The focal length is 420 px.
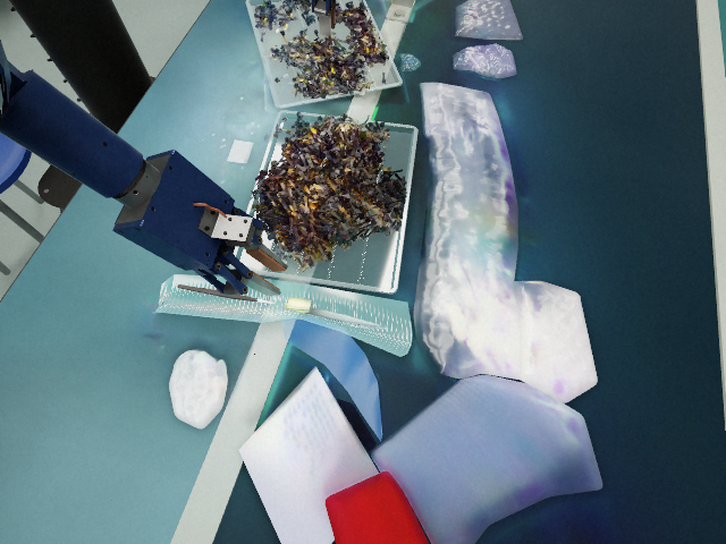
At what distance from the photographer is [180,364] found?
543mm

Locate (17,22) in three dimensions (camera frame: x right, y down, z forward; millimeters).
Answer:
(-1534, -1111, 1859)

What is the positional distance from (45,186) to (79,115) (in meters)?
1.003

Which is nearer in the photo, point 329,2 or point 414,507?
point 414,507

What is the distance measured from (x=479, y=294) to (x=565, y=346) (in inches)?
5.34

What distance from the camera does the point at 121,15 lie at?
1911mm

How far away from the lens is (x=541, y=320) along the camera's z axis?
59.5 cm

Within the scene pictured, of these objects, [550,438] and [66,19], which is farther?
[66,19]

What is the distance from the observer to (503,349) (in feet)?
1.895

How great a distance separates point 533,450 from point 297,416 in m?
0.303

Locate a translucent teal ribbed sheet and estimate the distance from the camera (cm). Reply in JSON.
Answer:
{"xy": [346, 302], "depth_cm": 60.1}

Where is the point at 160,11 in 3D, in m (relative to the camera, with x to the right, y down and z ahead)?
(-0.935, -1.203, 1.933)

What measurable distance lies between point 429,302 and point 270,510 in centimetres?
33.2

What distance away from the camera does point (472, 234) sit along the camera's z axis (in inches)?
25.53

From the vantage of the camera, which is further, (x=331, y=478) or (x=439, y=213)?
(x=439, y=213)

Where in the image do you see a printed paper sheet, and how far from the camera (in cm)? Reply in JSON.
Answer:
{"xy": [283, 457], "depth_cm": 51.5}

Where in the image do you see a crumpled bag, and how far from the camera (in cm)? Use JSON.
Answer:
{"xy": [503, 64], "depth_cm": 80.8}

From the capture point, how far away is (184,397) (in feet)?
1.727

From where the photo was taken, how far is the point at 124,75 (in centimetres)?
88.1

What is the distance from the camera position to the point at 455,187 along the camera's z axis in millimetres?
684

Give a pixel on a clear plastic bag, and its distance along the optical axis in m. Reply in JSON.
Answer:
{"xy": [486, 296], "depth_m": 0.608}
